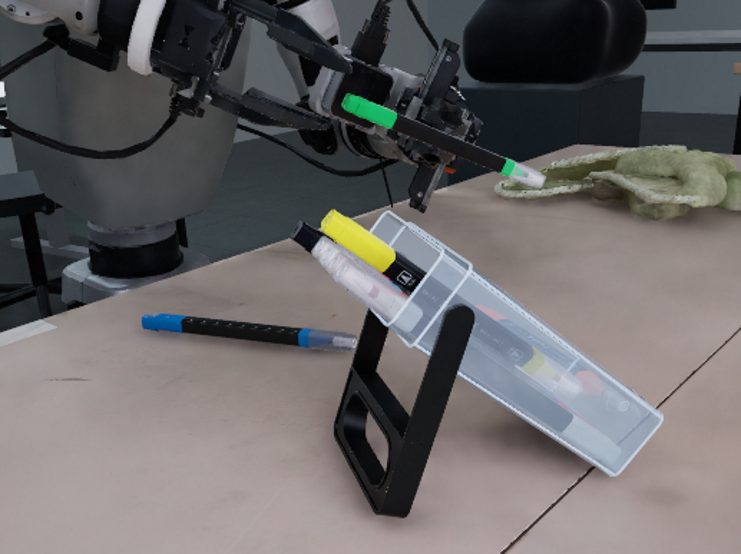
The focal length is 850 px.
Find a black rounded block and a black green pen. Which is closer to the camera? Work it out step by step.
Black rounded block: at (513, 22), depth ≈ 213.3 cm
Black green pen: at (377, 110), depth ≈ 50.0 cm
Depths: 50.0 < 213.3
Closer to the camera: black green pen
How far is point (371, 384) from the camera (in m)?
0.379
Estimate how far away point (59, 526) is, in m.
0.353
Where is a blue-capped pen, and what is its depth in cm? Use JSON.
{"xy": [197, 325], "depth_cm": 54.5}
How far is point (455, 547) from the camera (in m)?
0.326
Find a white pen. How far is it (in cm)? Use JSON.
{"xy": [351, 279], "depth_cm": 30.4}
